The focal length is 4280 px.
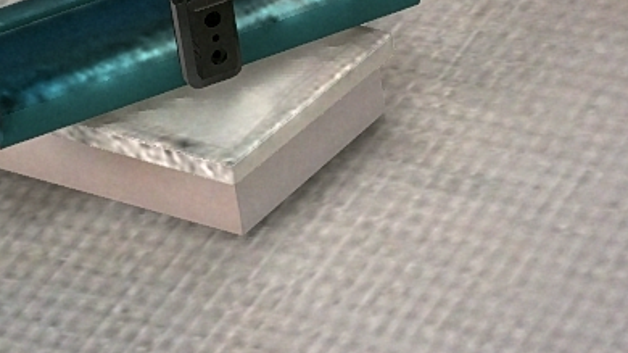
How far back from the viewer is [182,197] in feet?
5.175

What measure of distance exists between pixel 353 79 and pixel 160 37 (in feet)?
0.244

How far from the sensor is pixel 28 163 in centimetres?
162.0

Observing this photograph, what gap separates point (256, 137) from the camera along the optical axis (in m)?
1.549

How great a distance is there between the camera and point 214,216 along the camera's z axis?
5.158 feet

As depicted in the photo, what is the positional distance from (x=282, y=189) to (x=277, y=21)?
62 mm

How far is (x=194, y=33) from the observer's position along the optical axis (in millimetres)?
1553

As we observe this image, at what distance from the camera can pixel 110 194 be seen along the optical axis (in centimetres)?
160.1

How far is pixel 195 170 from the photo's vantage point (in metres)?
1.549

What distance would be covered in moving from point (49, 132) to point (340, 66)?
0.111 m

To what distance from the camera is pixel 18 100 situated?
61.07 inches

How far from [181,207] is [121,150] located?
32 mm

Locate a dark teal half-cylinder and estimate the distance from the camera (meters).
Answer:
(78,66), 1.560 meters

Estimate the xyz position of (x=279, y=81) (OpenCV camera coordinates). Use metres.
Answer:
(-0.013, -0.035, 1.581)

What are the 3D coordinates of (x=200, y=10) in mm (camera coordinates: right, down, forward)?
(-41, -60, 1546)
